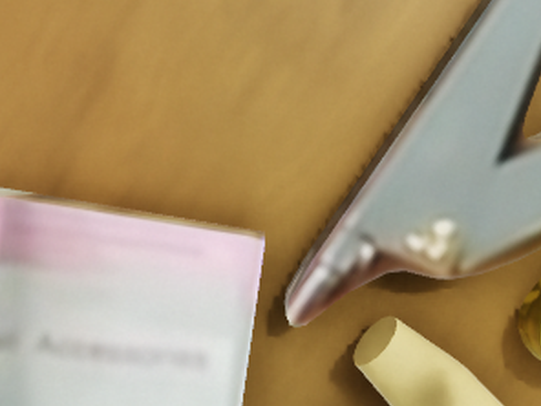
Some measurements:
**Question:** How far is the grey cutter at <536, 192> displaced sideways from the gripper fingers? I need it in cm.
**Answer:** 6.9 centimeters to the right, approximately.

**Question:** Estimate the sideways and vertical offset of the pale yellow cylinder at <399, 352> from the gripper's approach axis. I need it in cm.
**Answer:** The gripper should go 3.7 centimeters to the right and 2.5 centimeters down.

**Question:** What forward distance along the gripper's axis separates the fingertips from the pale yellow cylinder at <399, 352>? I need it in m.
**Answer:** Approximately 0.015 meters.

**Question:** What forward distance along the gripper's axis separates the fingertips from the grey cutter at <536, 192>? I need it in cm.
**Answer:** 3.4 centimeters from the fingertips.

